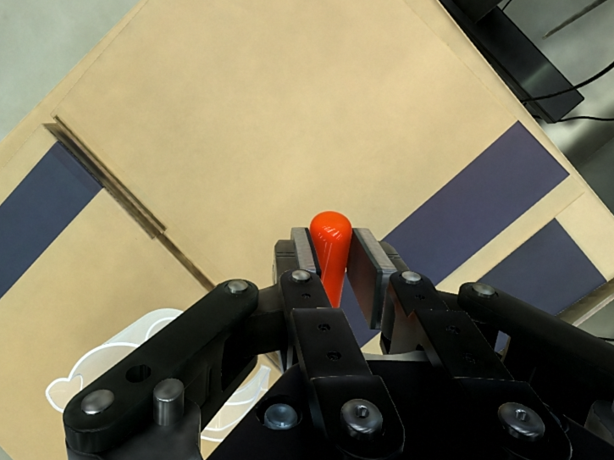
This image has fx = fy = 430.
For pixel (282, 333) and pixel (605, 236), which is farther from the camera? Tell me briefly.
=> Farther: pixel (605, 236)
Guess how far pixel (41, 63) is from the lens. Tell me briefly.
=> Estimated at 99.4 centimetres.
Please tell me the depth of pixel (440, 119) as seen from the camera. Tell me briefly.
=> Approximately 31.0 centimetres.
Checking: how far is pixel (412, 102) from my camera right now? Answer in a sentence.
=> It's 30.8 centimetres away.
